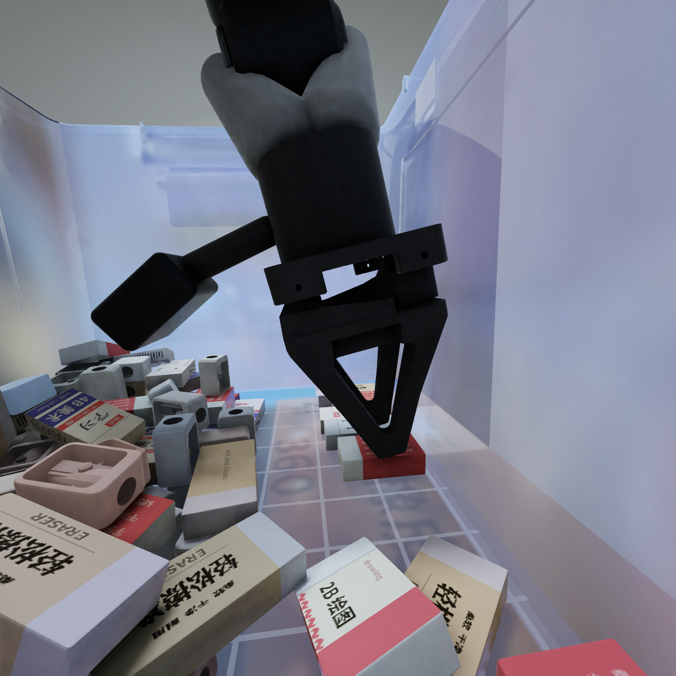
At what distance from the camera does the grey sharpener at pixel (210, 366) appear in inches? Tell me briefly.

The camera is 9.2 inches from the grey sharpener at pixel (210, 366).

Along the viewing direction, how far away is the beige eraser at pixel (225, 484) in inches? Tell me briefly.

5.1 inches from the camera.

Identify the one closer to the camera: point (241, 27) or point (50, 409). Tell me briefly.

That would be point (241, 27).

